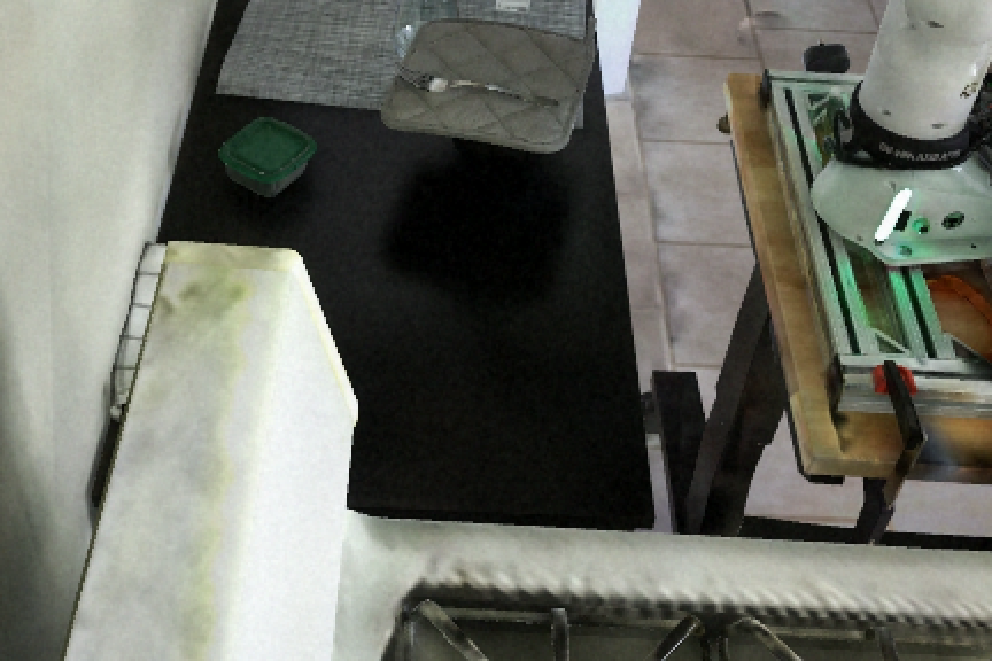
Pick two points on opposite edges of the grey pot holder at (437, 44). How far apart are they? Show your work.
Actual span ≈ 20.7 cm
Edges: (404, 58), (585, 88)
Apparent span = √((585 - 404)² + (88 - 58)²) = 183 px
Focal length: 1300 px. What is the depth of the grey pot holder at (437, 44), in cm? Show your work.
Depth = focal length · actual span / apparent span = 1300 · 20.7 / 183 = 147.0 cm
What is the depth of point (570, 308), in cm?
133.7
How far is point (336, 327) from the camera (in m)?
1.30
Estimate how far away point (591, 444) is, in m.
1.21
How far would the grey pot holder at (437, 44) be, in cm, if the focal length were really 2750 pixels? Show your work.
Depth = focal length · actual span / apparent span = 2750 · 20.7 / 183 = 311.1 cm
